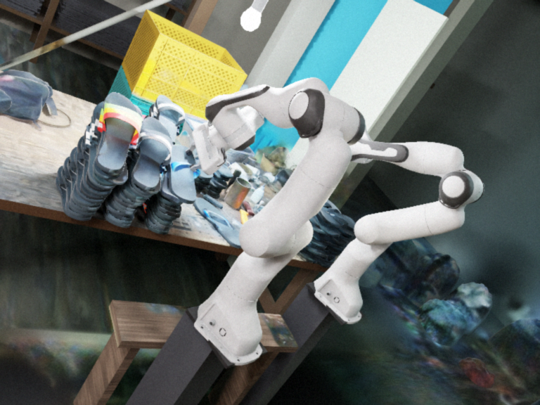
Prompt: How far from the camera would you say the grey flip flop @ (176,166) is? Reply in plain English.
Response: The photo places the grey flip flop @ (176,166) at a depth of 1.57 m.

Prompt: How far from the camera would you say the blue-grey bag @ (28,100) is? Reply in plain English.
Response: The photo places the blue-grey bag @ (28,100) at a depth of 1.70 m.

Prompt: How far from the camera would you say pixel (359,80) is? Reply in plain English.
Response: The photo places pixel (359,80) at a depth of 2.42 m.

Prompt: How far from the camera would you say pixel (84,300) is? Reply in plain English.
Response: The photo places pixel (84,300) at a depth of 2.10 m.

